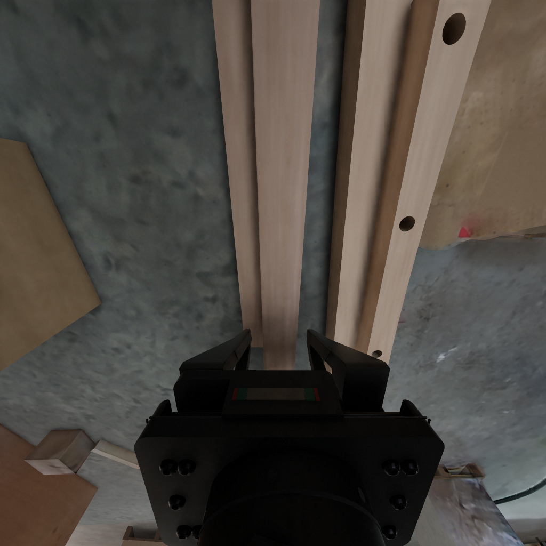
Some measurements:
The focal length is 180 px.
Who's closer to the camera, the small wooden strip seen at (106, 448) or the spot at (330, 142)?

the spot at (330, 142)

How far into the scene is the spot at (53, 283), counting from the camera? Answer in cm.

14.8 centimeters

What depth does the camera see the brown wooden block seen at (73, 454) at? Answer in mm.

281 millimeters

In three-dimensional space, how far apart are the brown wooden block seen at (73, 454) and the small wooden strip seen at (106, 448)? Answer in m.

0.041 meters

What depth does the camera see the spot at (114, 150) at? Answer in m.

0.134 meters

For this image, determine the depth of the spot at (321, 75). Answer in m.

0.117 meters

